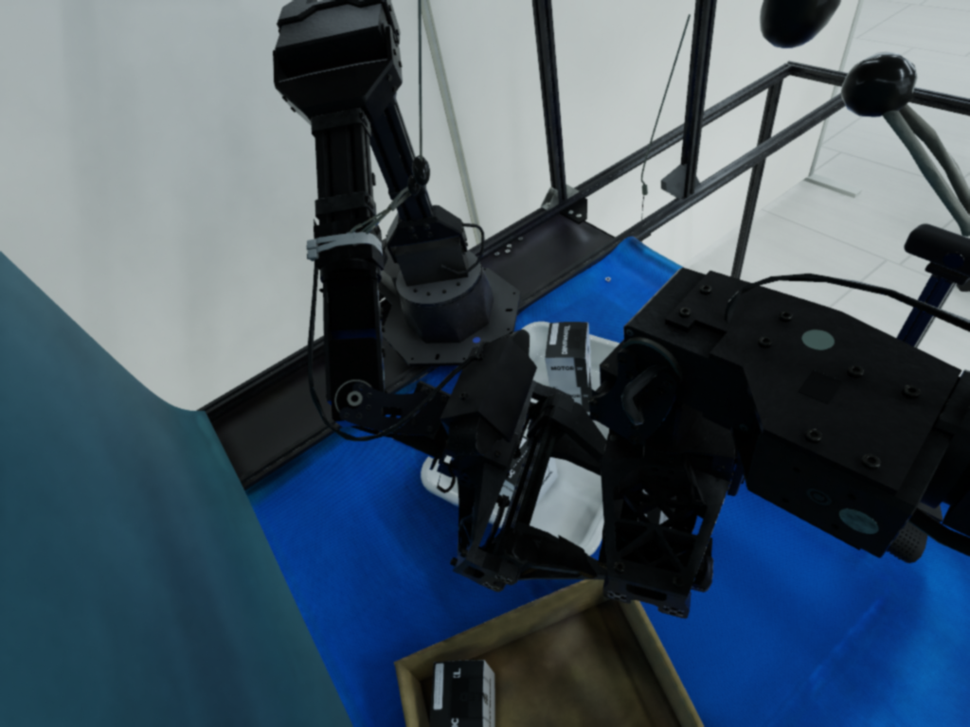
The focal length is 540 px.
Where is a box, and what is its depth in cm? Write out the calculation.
Pixel: (571, 340)
Opposite edges: (567, 321), (567, 387)
Size in pixels = 387 − 321 = 66 px
Actual size ≈ 8.0 cm
Distance from the camera = focal length × actual size / size in pixels = 540 × 8.0 / 66 = 65.5 cm
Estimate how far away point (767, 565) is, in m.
0.545
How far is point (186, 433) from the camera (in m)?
0.736
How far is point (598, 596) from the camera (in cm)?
53.2
